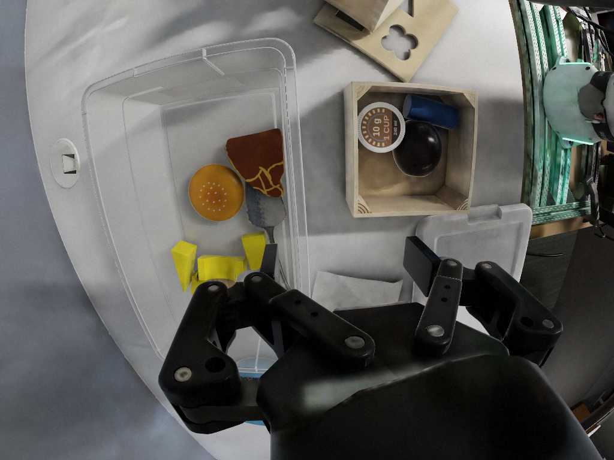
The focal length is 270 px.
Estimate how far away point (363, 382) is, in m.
0.07
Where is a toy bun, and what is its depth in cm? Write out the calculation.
Location: (222, 196)
Opposite edges: (195, 171), (237, 213)
Size in the image = √((237 - 195)² + (213 - 171)²) = 59 px
Physical size ≈ 7.0 cm
Distance = focal length × physical size / size in the image = 270 × 7.0 / 59 = 32.0 cm
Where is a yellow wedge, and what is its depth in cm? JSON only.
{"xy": [184, 269], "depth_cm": 32.9}
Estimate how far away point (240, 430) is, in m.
0.57
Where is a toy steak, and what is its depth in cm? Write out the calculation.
Location: (260, 151)
Opposite edges: (252, 134), (265, 195)
Size in the image = √((265 - 252)² + (195 - 134)²) = 62 px
Physical size ≈ 7.0 cm
Distance = focal length × physical size / size in the image = 270 × 7.0 / 62 = 30.5 cm
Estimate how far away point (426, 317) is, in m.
0.08
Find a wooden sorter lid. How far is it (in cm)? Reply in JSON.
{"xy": [433, 27], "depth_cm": 23.3}
